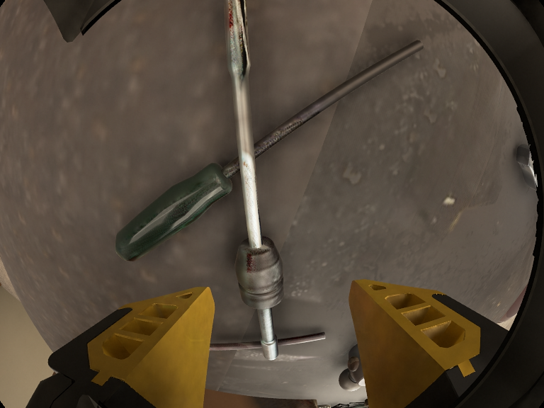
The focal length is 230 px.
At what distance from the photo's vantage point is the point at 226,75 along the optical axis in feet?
0.261

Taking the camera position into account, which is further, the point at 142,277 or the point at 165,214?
the point at 142,277

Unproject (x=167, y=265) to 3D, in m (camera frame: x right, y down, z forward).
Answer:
(-0.057, 0.034, 0.115)

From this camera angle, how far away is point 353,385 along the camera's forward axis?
141mm

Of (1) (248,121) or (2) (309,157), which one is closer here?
(1) (248,121)

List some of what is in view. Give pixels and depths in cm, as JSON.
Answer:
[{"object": "green handled screwdriver", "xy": [145, 239], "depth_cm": 8.7}]

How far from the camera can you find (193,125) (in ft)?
0.286

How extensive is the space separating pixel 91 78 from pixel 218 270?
0.118m

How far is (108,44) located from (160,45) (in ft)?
0.095

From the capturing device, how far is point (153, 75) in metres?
0.077

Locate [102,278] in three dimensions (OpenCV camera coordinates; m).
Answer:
(-0.114, 0.050, 0.121)

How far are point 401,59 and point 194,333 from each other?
0.133 meters

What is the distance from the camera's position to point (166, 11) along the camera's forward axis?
0.216 ft

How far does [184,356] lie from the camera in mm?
60

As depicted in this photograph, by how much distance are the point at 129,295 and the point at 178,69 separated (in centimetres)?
13.8

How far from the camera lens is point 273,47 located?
7.5 cm

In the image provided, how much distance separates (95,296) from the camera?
129 mm
